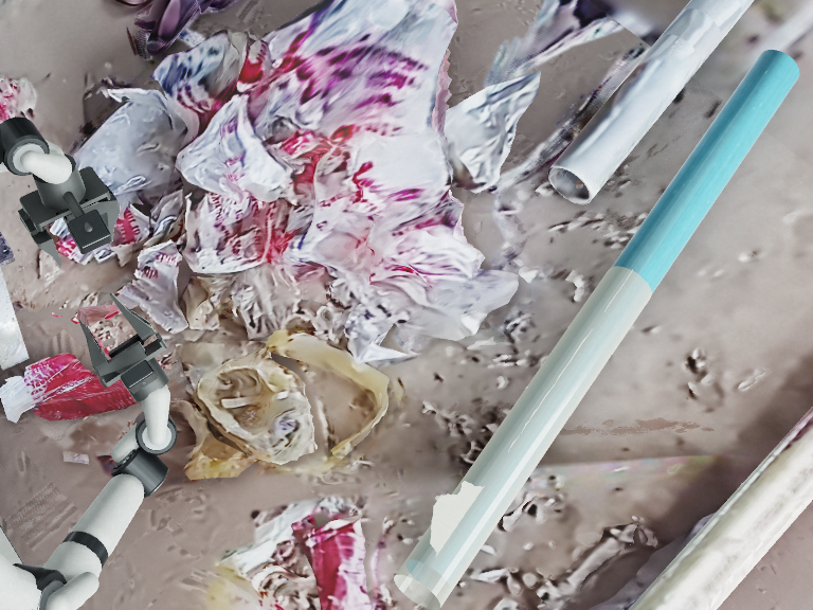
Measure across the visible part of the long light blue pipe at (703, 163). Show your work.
Physical size ≈ 7.9 cm
Opposite edges: (690, 154), (728, 181)
Size in pixels = sqrt((728 - 690)^2 + (181 - 154)^2) = 47 px
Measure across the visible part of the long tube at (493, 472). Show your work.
Physical size ≈ 65.2 cm
Opposite edges: (409, 598), (631, 270)
Size in pixels = sqrt((631 - 409)^2 + (598 - 270)^2) = 396 px
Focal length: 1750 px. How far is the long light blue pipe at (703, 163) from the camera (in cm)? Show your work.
Depth = focal length * physical size / size in pixels = 1750 * 7.9 / 47 = 294.1 cm
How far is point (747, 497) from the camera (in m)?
2.642
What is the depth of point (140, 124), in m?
3.032
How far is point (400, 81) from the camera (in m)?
3.001
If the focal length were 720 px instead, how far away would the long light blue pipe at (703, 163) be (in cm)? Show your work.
Depth = focal length * physical size / size in pixels = 720 * 7.9 / 47 = 121.0 cm
